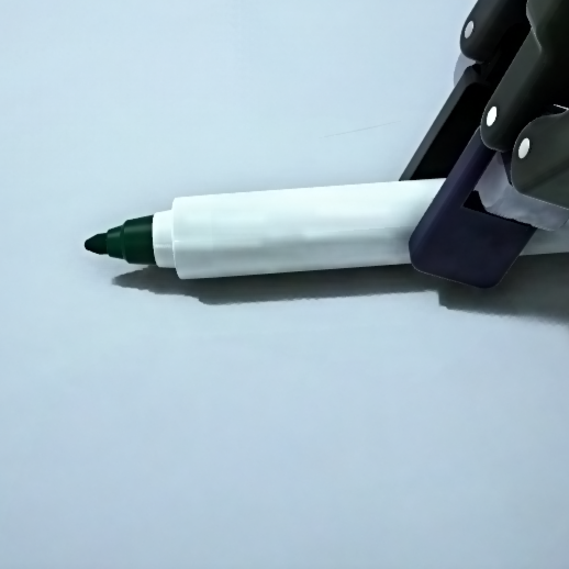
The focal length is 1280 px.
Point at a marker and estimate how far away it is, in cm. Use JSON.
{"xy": [397, 212], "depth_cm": 28.0}
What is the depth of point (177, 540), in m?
0.238
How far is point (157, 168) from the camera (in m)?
0.326
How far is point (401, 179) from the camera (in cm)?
29.5
